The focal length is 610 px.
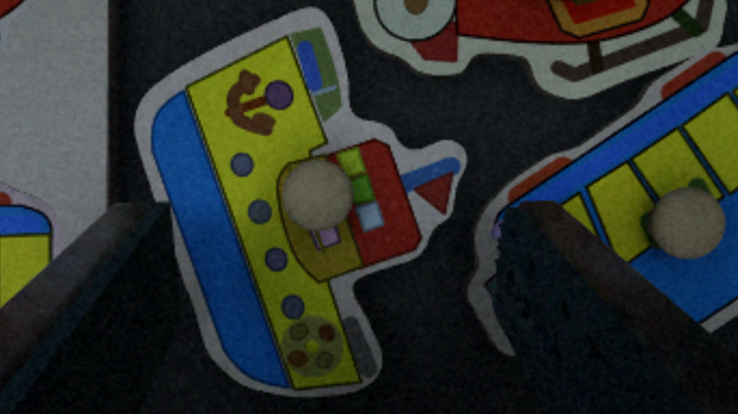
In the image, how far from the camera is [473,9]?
12.7cm

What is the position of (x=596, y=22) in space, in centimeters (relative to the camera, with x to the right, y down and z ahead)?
(4.5, -3.7, 12.9)

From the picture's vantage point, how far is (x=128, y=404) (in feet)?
0.229

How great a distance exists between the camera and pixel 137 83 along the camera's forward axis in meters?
0.125

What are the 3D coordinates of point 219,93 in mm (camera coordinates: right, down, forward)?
(-32, -23, 123)

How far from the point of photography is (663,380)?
0.052 m

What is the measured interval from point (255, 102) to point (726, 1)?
3.94 inches

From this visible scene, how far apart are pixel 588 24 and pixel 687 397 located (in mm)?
97

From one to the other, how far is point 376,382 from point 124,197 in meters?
0.066

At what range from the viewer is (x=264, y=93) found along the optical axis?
0.124 metres

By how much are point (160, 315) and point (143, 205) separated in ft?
0.055

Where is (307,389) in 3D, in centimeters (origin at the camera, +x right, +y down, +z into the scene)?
(-1.3, 3.7, 12.3)

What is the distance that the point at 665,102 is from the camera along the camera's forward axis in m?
0.130

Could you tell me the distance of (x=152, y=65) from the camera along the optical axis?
125mm

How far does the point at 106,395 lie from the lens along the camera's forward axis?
6.3 centimetres

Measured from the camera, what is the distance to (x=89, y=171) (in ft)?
0.387
